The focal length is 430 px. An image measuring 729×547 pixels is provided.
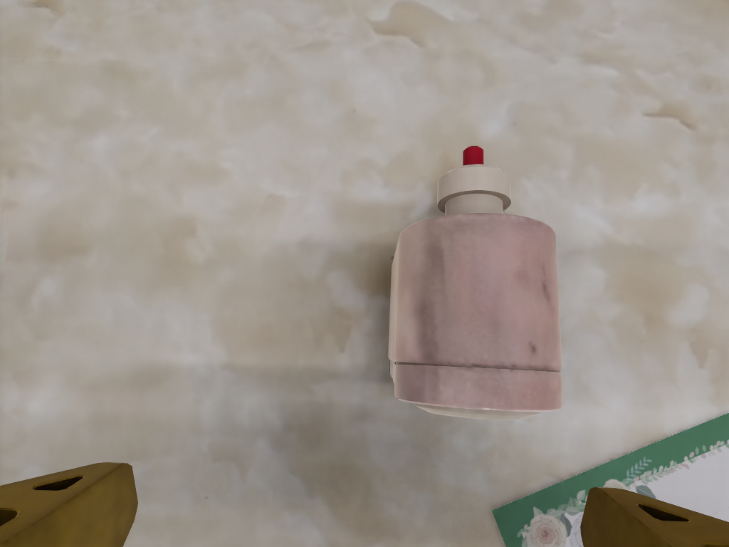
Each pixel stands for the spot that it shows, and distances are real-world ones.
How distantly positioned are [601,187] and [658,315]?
2.82 inches

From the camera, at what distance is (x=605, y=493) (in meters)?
0.081

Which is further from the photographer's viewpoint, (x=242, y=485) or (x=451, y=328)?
(x=242, y=485)

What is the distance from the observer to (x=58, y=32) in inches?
9.82

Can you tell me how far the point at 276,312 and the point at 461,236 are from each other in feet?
0.384

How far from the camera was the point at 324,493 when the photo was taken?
202 millimetres

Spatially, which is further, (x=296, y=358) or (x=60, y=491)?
(x=296, y=358)

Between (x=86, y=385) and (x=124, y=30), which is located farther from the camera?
(x=124, y=30)

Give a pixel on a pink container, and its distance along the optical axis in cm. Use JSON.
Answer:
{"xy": [492, 304], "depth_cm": 12.7}

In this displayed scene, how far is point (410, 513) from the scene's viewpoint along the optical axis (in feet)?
0.655

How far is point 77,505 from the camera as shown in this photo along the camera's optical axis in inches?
2.82

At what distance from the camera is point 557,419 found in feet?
0.677

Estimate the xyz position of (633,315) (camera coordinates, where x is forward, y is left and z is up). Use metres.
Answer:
(0.215, -0.135, -0.021)

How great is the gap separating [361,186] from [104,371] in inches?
6.32

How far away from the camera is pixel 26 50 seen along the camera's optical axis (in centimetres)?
24.8

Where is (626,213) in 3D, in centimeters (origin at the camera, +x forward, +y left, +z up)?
(22.5, -13.8, 3.2)

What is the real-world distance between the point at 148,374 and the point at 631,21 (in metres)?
0.328

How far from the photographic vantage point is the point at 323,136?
0.235 metres
